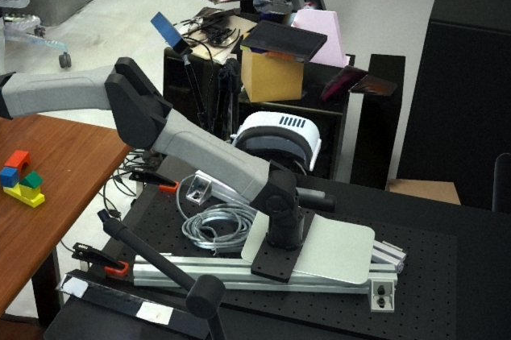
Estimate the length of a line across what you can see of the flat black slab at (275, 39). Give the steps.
Real size ≈ 24.7 cm
Edges: (248, 33), (319, 49)
Size in the image = √((319 − 248)² + (49 − 33)²) = 73 px
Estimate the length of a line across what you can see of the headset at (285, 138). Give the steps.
Real size ≈ 17.2 cm
Edges: (239, 126), (320, 147)
Size in the image = √((320 − 239)² + (147 − 126)²) = 84 px
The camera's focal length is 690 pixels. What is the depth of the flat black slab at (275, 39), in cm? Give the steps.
Depth = focal length × real size ÷ size in the image = 690 × 24.7 ÷ 73 = 233.5 cm
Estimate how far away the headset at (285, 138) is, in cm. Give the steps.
Depth = focal length × real size ÷ size in the image = 690 × 17.2 ÷ 84 = 141.3 cm
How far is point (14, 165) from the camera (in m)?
1.433
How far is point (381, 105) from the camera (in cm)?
239.1
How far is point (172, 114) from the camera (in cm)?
114.3
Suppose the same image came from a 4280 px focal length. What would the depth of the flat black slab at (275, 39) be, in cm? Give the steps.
Depth = focal length × real size ÷ size in the image = 4280 × 24.7 ÷ 73 = 1448.2 cm
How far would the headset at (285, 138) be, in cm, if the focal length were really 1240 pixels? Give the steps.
Depth = focal length × real size ÷ size in the image = 1240 × 17.2 ÷ 84 = 253.9 cm
